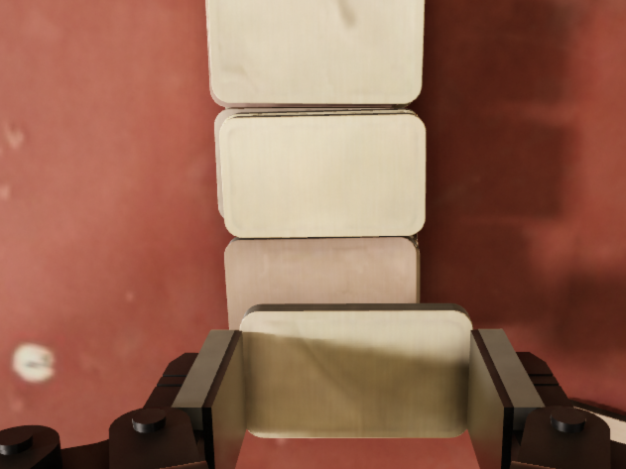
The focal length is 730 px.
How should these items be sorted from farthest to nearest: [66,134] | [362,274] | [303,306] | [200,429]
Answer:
[66,134] > [362,274] > [303,306] > [200,429]

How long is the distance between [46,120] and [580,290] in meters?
0.16

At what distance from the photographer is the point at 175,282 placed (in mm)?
213

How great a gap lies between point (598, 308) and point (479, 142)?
0.06 meters

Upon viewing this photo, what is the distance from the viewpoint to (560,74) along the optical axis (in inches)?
7.54

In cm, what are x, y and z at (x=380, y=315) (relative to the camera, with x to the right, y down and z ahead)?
(1.4, 1.6, 14.8)

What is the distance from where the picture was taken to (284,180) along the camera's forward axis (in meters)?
0.17

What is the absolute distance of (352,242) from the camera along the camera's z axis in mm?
180

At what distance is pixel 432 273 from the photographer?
0.681ft

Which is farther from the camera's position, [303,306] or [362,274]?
[362,274]

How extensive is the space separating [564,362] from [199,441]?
13.1cm

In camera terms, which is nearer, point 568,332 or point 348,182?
point 348,182

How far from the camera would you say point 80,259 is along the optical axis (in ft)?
0.70

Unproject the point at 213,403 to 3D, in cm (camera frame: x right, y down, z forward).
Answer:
(-1.6, 2.8, 12.1)

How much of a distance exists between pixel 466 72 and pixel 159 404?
118mm

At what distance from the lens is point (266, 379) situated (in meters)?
0.15

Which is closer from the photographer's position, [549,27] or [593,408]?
[549,27]

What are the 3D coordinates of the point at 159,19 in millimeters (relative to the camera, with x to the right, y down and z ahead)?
(-40, -57, 195)

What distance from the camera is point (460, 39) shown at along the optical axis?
0.626 feet

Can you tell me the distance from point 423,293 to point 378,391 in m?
0.06

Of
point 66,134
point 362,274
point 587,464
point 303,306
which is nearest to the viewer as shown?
point 587,464

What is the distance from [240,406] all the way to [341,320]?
0.087 feet

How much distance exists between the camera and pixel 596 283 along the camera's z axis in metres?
0.20
